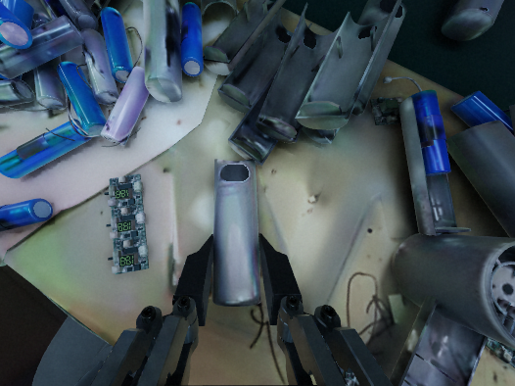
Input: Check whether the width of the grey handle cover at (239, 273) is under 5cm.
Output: yes
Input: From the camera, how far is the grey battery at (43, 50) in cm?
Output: 14.0cm
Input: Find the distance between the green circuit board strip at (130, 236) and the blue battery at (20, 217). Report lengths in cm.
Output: 7.3cm
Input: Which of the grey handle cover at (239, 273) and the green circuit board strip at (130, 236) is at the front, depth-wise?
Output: the grey handle cover
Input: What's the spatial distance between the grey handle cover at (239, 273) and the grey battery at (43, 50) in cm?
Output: 21.6cm
